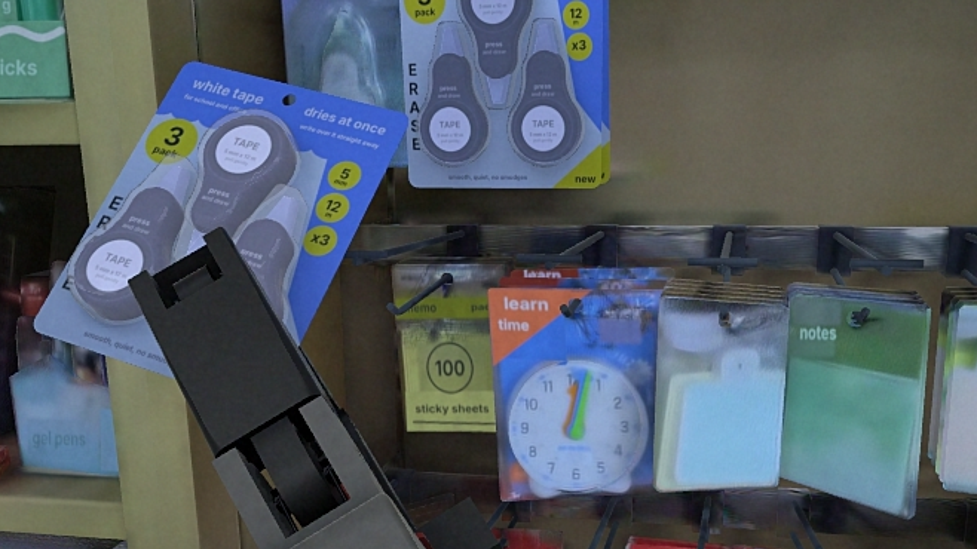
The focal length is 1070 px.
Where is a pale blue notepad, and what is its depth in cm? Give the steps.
Position in the image: (723, 431)
Opposite edges: (712, 489), (724, 299)
Size in pixels = sqrt((724 - 712)**2 + (489 - 299)**2) = 190 px
True size ~ 11.7 cm
Depth = focal length * true size / size in pixels = 1070 * 11.7 / 190 = 65.9 cm
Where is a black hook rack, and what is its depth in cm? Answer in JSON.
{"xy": [951, 252], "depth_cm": 74.0}
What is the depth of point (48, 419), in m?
0.73
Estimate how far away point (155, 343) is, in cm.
48.5
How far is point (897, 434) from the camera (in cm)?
61.0
